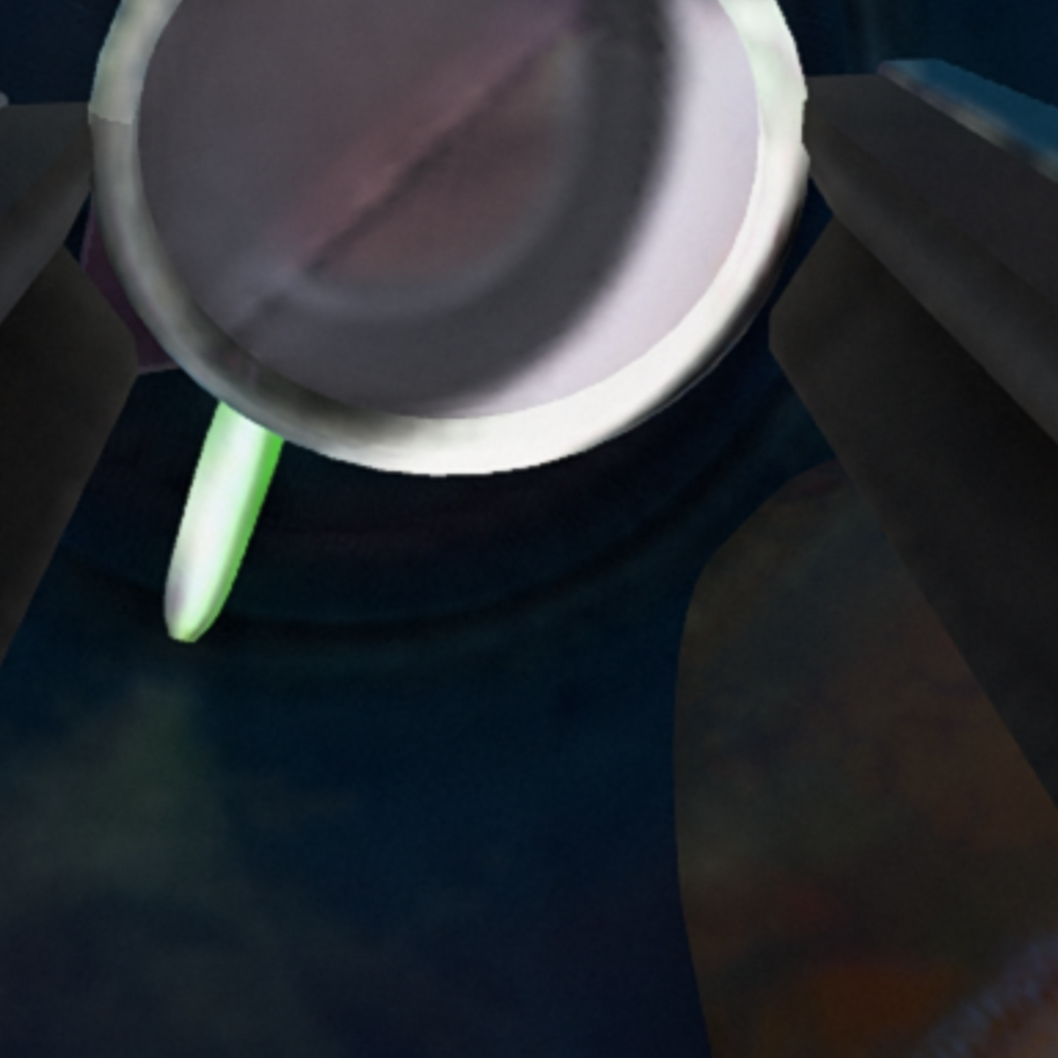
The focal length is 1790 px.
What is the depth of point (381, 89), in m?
0.119
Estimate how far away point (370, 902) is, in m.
0.225
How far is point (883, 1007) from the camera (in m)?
0.170
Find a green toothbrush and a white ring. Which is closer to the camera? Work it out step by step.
Green toothbrush: at (216, 555), depth ≈ 28.7 cm
White ring: at (568, 177), depth ≈ 12.3 cm
Depths: 12.3 < 28.7
Closer to the camera: white ring
